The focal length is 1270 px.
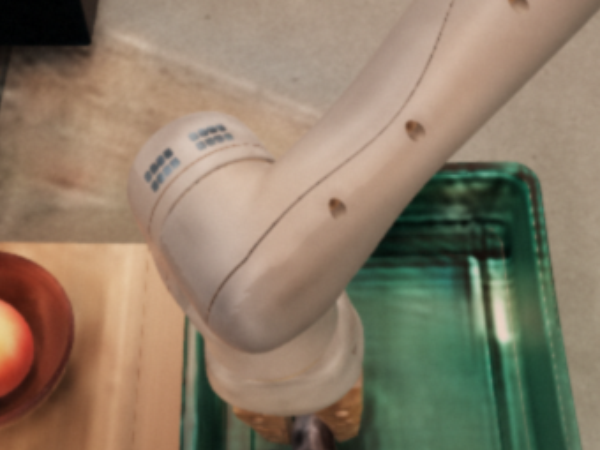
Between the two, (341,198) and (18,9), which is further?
(18,9)

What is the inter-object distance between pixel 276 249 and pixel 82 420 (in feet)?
1.306

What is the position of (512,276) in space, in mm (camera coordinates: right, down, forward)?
(169, 41, 1001)

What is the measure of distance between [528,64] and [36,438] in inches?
19.81

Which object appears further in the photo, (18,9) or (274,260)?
(18,9)

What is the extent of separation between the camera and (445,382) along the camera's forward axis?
0.956 m

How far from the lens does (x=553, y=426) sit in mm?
883

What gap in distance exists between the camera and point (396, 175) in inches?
24.63

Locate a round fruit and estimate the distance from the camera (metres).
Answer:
(0, 357), 0.911 metres

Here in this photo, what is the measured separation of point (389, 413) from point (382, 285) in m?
0.109

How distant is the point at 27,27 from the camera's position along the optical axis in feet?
5.545

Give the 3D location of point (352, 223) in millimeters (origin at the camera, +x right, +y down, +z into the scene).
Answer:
(26, -1, 623)

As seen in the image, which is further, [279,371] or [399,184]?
[279,371]

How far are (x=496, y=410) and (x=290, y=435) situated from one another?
159 mm

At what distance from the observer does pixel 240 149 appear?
654 millimetres

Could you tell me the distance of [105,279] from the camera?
3.343ft

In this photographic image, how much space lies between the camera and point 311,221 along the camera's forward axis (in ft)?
2.018

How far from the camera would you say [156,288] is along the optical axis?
39.89 inches
